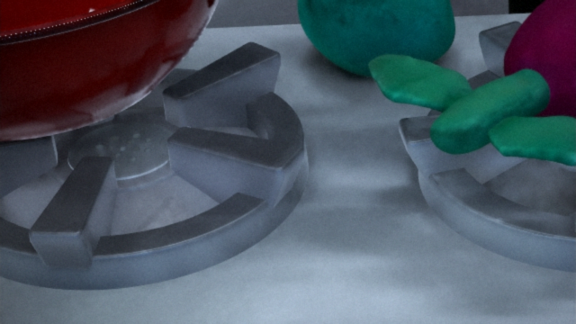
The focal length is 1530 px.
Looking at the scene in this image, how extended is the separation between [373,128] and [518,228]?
0.101 m

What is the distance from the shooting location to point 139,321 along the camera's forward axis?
47.9 cm

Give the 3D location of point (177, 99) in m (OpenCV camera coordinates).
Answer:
(-0.040, -0.022, 0.550)

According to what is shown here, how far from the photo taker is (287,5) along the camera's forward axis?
5.555 feet

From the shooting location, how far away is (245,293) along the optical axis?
487 millimetres

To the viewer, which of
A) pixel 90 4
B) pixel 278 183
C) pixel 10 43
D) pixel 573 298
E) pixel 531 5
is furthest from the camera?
pixel 531 5

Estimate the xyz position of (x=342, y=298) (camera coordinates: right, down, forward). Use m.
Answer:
(0.017, 0.043, 0.480)

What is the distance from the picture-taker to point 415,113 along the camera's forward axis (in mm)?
576

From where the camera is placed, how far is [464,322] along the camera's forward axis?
1.522 feet

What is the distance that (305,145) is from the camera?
546mm

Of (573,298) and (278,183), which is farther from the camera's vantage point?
(278,183)

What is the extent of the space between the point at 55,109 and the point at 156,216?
0.065 metres

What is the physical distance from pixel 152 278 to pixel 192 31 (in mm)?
81

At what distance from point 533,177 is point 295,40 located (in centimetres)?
15.8

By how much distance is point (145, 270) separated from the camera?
1.620 ft

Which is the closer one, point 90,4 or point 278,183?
point 278,183

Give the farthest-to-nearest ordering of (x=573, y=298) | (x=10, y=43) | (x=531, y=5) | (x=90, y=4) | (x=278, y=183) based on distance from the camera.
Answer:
(x=531, y=5)
(x=90, y=4)
(x=278, y=183)
(x=573, y=298)
(x=10, y=43)

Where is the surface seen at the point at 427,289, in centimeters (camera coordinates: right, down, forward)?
(4.4, 4.0, 48.0)

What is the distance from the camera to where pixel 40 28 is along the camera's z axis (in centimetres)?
43.7

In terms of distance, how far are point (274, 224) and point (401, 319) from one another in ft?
0.222

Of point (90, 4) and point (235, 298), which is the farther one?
point (90, 4)

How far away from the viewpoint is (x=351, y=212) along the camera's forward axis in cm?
52.2

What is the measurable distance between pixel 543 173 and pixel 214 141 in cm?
11.1
